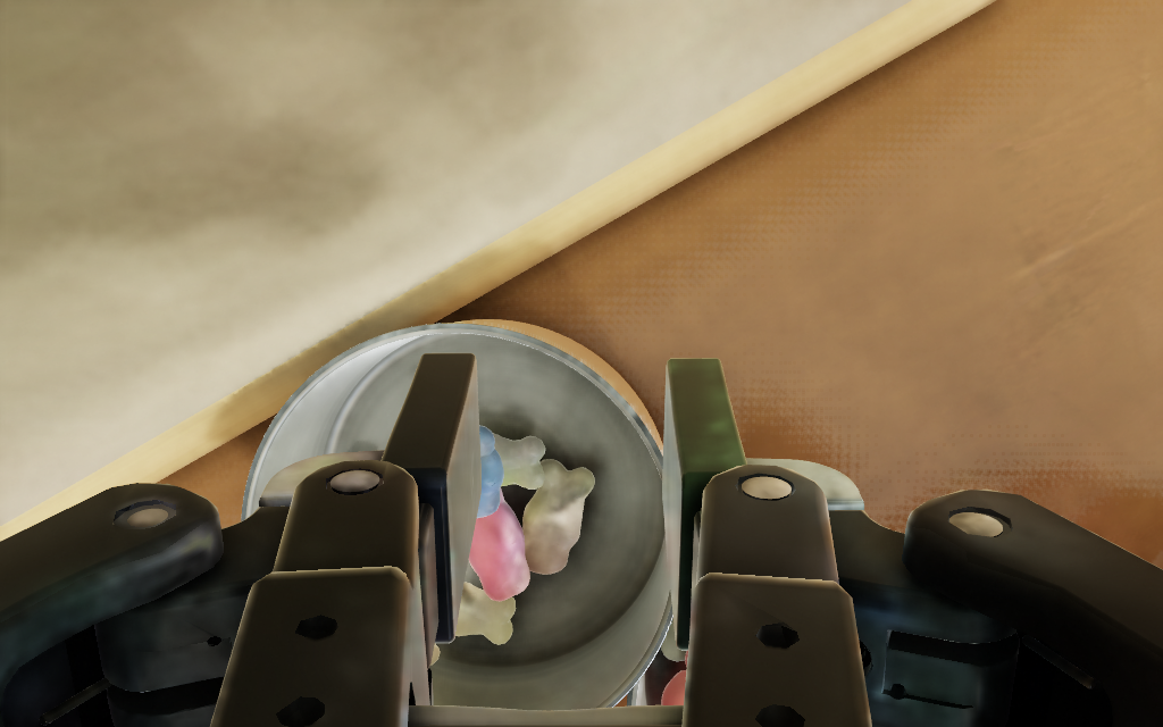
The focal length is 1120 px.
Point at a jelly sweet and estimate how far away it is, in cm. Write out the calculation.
Position in the image: (551, 524)
Edge pixels: (537, 573), (567, 470)
Size in pixels = sqrt((567 - 537)^2 + (573 - 470)^2) = 107 px
Physical size ≈ 2.3 cm
Distance = focal length * physical size / size in pixels = 1120 * 2.3 / 107 = 24.1 cm
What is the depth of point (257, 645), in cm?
7.6
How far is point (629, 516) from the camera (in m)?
0.25
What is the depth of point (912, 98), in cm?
25.0
